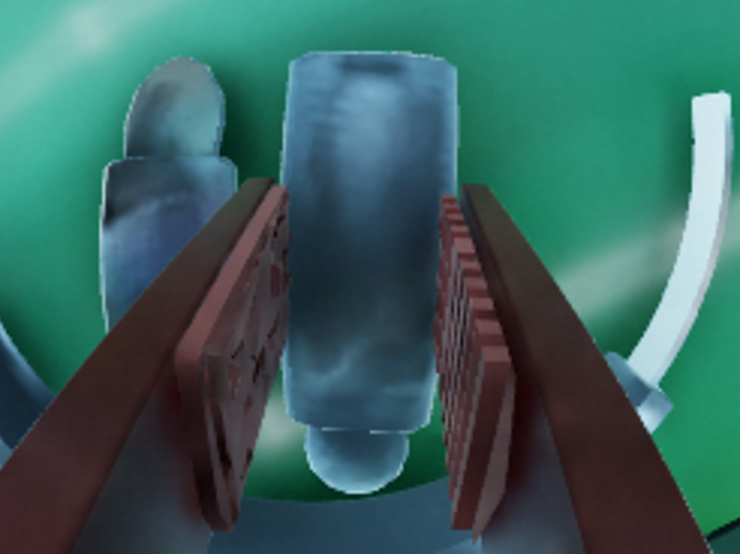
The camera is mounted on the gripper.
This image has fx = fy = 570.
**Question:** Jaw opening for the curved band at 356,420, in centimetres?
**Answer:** 2.1 cm

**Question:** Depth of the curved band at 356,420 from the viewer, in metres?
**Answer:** 0.087 m

